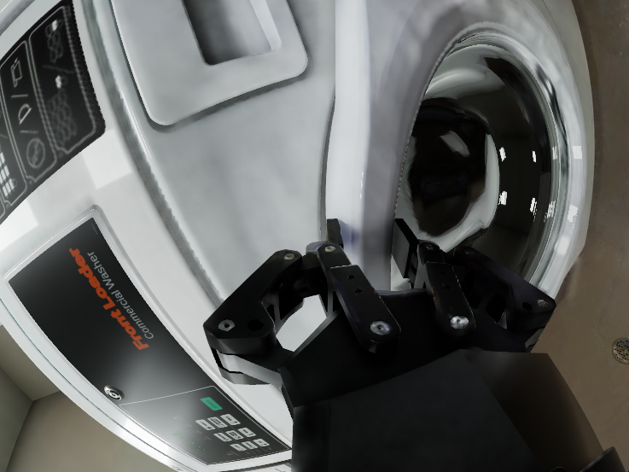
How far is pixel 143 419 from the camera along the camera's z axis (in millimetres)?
204

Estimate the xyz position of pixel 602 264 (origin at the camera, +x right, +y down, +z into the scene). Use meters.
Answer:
(0.879, 0.087, 0.496)

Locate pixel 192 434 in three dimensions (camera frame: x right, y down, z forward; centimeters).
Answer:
(-13.5, 22.2, 22.5)

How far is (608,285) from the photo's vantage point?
0.48 metres

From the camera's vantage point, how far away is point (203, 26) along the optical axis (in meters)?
0.11

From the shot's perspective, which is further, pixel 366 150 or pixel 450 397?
pixel 366 150

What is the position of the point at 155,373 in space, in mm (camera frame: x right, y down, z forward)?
(-132, 115, 181)

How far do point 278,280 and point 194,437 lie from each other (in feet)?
0.89

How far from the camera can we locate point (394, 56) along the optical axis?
123 mm

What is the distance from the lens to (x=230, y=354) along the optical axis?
0.08 meters

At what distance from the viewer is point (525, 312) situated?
7.7 cm

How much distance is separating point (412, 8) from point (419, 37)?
0.02 metres

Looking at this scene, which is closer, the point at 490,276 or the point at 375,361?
the point at 375,361

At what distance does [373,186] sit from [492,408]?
0.12 metres

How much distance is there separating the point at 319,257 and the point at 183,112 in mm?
102

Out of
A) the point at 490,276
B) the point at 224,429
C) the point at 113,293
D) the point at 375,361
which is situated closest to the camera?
the point at 375,361

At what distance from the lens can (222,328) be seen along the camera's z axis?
0.08m

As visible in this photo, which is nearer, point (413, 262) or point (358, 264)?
point (413, 262)

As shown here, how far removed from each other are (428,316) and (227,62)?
0.490 feet

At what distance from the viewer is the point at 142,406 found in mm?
195

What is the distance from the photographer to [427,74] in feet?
0.45

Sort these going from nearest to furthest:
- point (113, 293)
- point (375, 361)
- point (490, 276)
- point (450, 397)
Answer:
point (450, 397), point (375, 361), point (490, 276), point (113, 293)

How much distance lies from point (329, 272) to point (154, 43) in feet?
0.47
